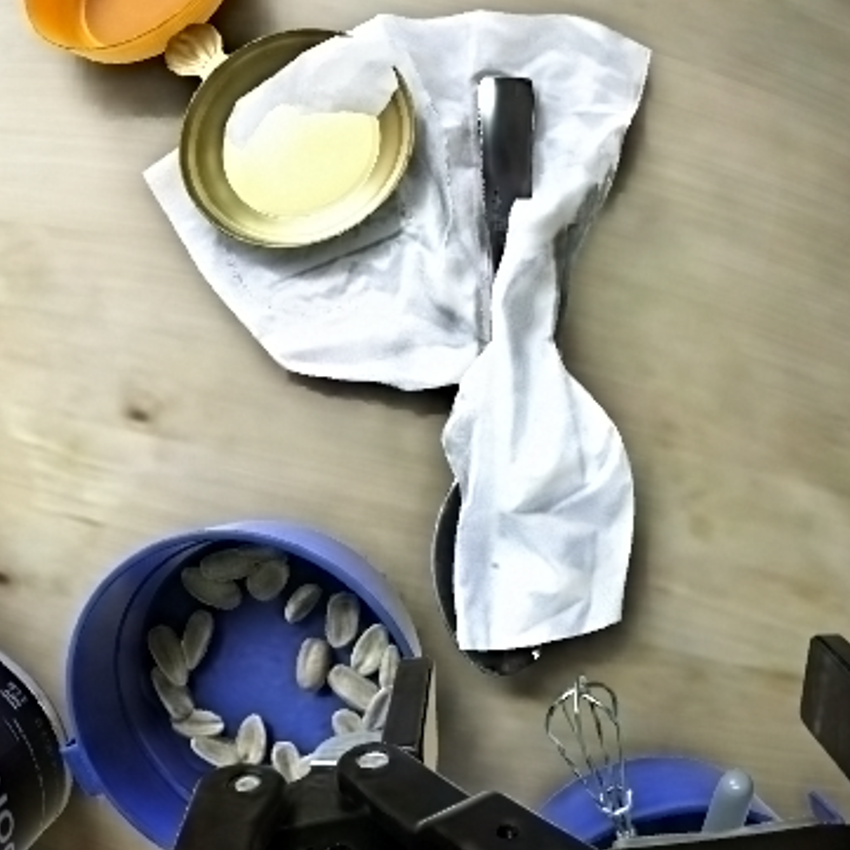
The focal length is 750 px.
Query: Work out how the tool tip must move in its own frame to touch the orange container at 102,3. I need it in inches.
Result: left by 6.5 inches, up by 8.1 inches and forward by 3.6 inches
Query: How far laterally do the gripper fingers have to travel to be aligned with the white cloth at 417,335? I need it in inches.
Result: left by 1.9 inches
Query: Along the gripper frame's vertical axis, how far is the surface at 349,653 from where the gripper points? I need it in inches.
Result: down by 1.0 inches
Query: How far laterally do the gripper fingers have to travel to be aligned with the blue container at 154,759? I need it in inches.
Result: left by 5.4 inches
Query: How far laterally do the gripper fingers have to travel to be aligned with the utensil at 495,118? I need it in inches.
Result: left by 1.0 inches
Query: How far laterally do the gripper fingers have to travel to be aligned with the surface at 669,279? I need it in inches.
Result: right by 1.3 inches
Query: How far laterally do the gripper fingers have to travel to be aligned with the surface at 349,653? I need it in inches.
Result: left by 2.8 inches
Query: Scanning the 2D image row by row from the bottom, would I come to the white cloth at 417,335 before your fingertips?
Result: no
